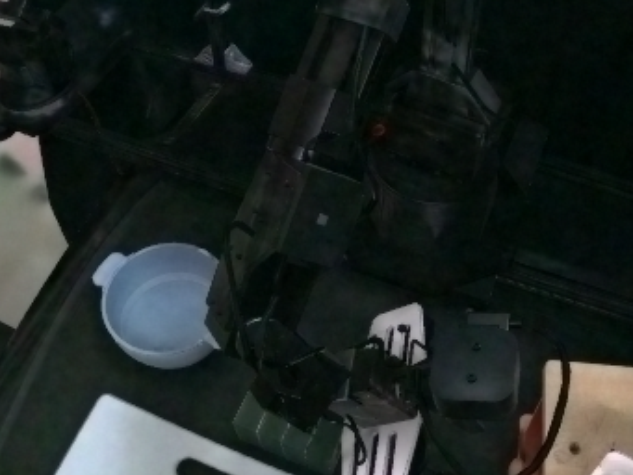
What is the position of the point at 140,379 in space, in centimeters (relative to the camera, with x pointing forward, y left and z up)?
(66.3, 16.6, -13.1)

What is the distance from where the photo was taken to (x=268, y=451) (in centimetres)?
61.6

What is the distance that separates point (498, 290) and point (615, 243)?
0.492ft

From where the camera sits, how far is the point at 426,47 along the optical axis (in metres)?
0.57

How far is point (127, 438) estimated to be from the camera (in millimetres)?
619

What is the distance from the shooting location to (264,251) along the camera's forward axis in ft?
1.19

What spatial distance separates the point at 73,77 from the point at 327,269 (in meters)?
0.60

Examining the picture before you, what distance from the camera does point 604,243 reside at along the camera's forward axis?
0.74 meters

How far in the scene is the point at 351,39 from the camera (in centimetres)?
37.7

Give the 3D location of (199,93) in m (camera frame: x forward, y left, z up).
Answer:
(0.901, 0.149, 0.178)

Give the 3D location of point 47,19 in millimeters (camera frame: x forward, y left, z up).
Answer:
(774, 312, 242)

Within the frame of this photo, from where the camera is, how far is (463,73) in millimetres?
575

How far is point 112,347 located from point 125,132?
598 mm

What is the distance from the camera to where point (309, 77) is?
0.39 meters

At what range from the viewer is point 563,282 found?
2.273ft
